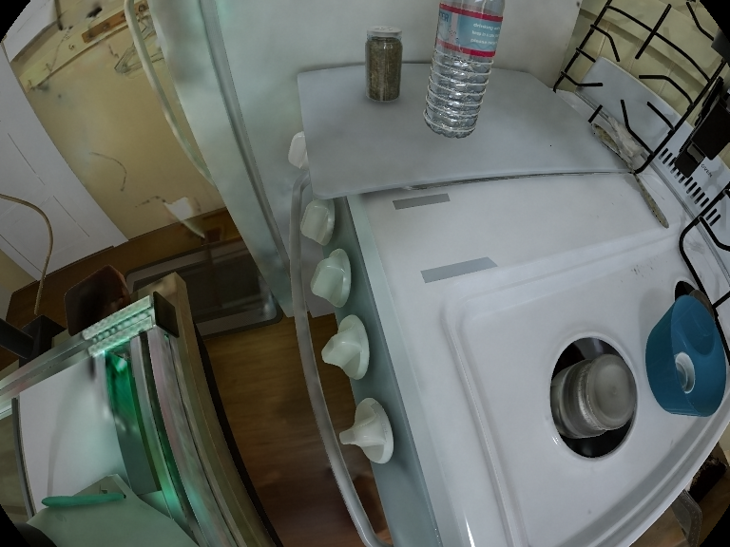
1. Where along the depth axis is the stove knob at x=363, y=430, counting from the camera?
approximately 180 millimeters
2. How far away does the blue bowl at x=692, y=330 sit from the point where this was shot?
approximately 171 millimeters
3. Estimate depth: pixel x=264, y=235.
approximately 661 millimeters
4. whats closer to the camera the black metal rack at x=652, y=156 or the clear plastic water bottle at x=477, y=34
the clear plastic water bottle
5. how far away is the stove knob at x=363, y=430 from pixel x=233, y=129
approximately 473 millimeters
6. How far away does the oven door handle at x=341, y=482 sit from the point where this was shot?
approximately 248 millimeters
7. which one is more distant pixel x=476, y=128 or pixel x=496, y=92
pixel x=496, y=92
